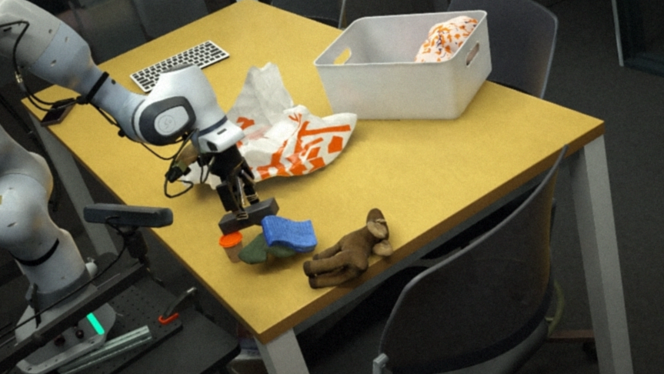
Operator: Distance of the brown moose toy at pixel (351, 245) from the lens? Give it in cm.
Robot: 178
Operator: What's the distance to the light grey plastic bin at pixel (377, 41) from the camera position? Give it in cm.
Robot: 253
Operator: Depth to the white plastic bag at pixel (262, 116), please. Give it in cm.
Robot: 241
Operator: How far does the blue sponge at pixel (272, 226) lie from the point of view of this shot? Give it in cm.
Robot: 185
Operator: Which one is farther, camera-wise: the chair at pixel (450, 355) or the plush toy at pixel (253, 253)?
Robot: plush toy
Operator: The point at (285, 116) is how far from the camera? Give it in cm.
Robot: 221
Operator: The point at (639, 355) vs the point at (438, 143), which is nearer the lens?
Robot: point at (438, 143)
